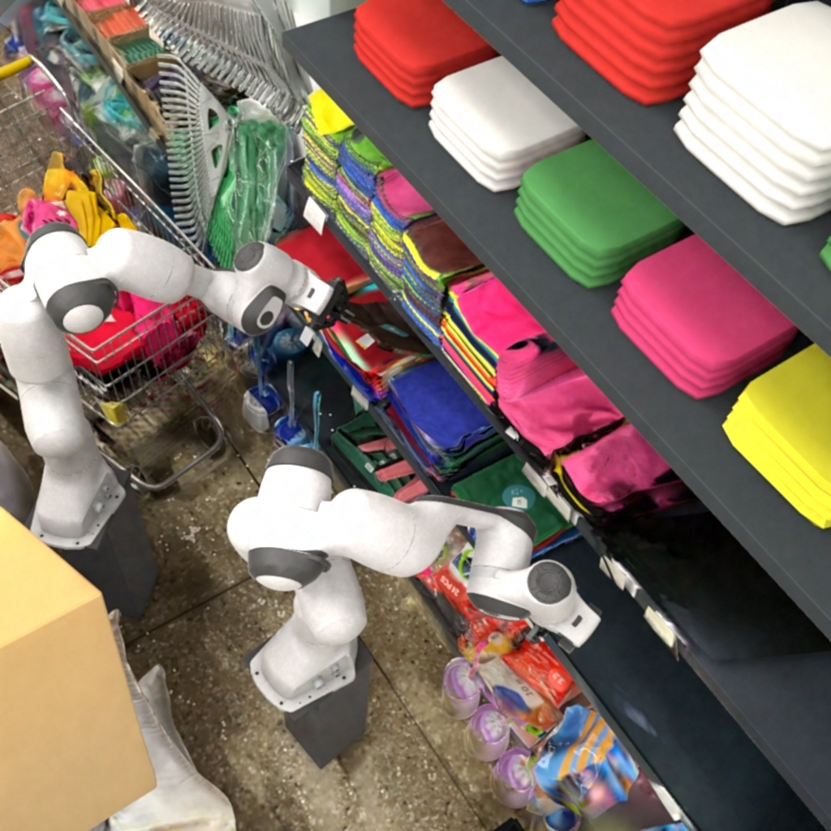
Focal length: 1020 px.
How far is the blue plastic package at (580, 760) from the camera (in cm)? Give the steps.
Real span ≈ 19.3 cm
Opposite edges: (547, 739), (628, 791)
Span in the image = √((628 − 547)² + (791 − 739)²) = 96 px
Depth = focal length × real span ÷ span in the image = 1020 × 19.3 ÷ 96 = 205.1 cm
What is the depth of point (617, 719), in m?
2.052
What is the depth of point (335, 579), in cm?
175.2
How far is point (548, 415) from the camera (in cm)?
198.3
